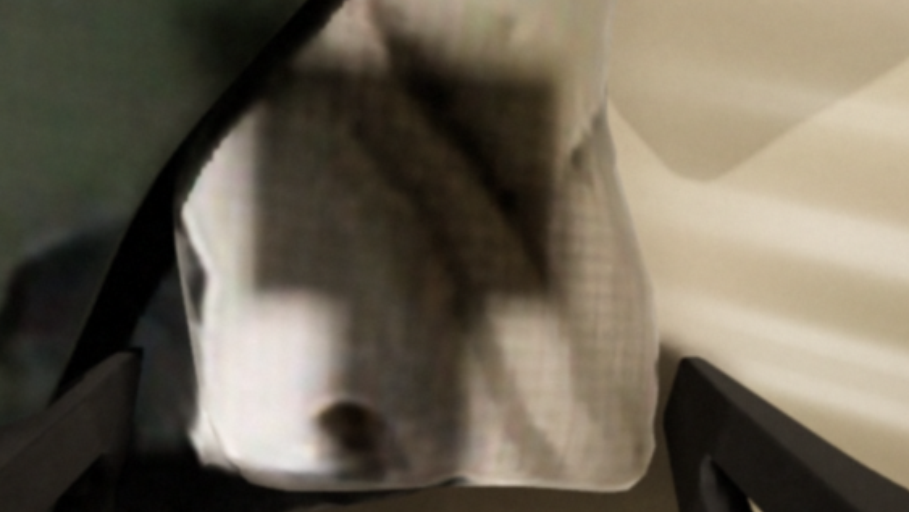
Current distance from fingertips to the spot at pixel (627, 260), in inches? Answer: 1.6 inches.
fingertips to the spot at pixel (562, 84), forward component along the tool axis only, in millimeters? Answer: 17 millimeters.
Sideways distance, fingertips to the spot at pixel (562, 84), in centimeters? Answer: Right by 2.2 centimeters.
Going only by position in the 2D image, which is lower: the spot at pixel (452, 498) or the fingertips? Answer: The spot at pixel (452, 498).
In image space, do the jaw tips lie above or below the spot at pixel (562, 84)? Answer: Below.
